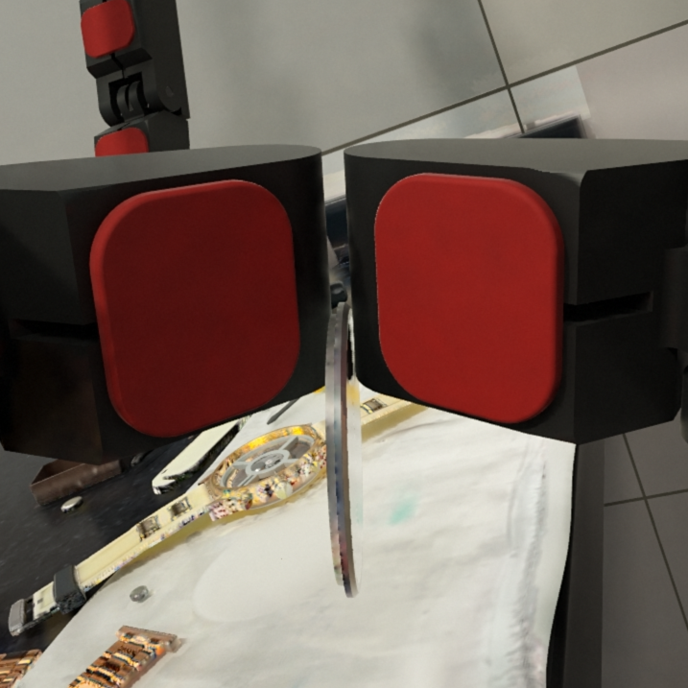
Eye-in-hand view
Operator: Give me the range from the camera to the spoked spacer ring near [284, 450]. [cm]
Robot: 37 centimetres
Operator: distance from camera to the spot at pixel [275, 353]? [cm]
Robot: 13 centimetres
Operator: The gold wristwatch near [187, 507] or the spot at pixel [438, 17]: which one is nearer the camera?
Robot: the gold wristwatch near [187, 507]
